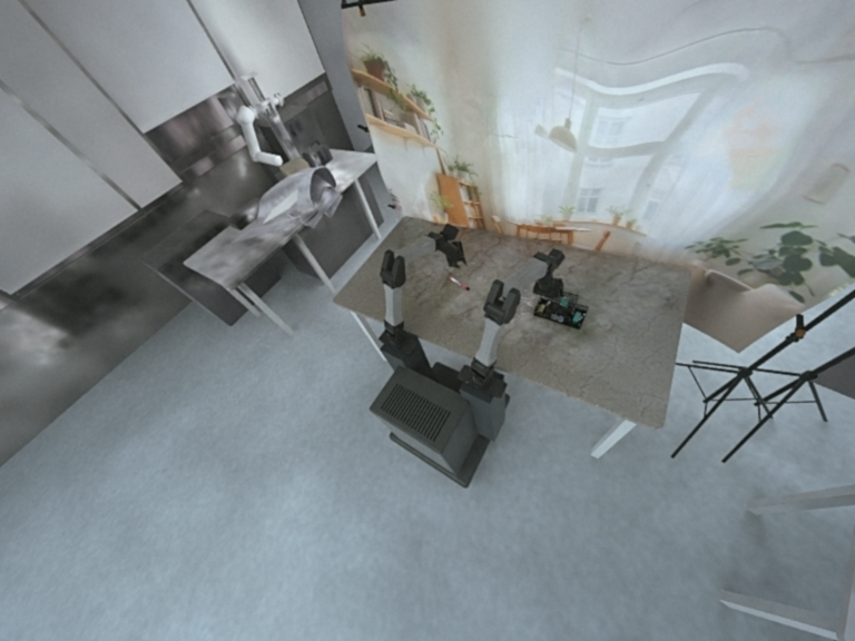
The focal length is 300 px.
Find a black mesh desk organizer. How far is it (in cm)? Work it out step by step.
Location: (568, 311)
Edge pixels: (539, 300), (585, 314)
Span in pixels = sqrt((585 - 539)^2 + (314 - 300)^2) = 48 px
True span: about 20.8 cm
Distance = focal length * true span / span in pixels = 300 * 20.8 / 48 = 130.0 cm
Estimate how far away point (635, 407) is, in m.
1.088
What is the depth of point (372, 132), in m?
1.660
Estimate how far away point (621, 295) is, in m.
1.362
